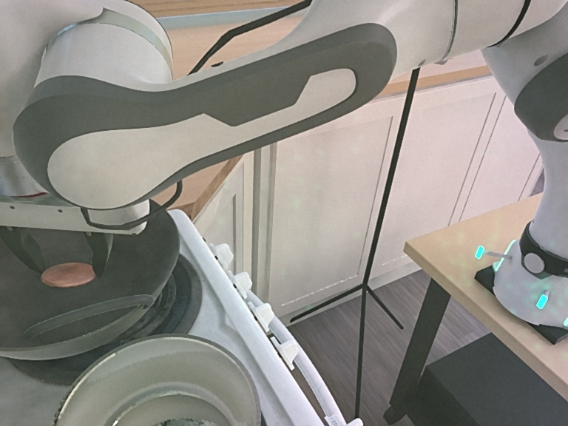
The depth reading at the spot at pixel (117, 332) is 48.1 cm.
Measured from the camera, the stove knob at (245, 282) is 70.7 cm away.
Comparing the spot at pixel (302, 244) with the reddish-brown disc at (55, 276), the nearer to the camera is the reddish-brown disc at (55, 276).
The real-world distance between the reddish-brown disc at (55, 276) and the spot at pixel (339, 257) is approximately 116.6 cm.
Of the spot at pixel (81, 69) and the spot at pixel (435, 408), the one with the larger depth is the spot at pixel (435, 408).
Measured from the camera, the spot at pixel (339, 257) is 161.0 cm away.
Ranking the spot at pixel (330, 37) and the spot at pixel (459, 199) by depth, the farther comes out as the spot at pixel (459, 199).
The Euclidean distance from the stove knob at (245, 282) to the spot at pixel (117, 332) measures 25.4 cm.
